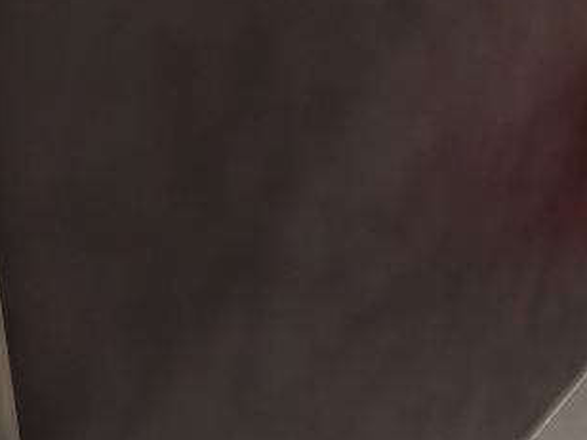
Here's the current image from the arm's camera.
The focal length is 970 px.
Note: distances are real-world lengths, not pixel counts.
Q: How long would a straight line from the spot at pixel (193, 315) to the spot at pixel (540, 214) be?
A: 34 millimetres
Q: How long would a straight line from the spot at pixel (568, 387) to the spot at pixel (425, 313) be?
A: 25 millimetres
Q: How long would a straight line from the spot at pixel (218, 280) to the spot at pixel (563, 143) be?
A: 35 millimetres
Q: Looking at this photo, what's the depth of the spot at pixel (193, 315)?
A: 46 millimetres
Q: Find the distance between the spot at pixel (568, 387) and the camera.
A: 80 millimetres
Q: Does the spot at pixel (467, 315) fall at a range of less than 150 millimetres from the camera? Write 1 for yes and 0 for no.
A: 1
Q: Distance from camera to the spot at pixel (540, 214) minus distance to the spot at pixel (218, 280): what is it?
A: 24 millimetres
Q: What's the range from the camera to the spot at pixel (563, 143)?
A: 71 millimetres
